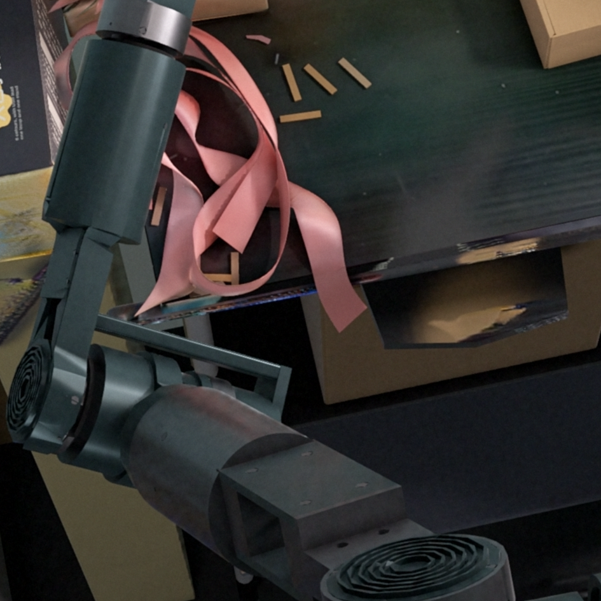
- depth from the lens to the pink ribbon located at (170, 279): 1.57 metres
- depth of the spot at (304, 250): 1.58 metres
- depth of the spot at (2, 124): 1.53 metres
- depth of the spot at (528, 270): 1.72 metres
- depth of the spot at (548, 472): 2.37 metres
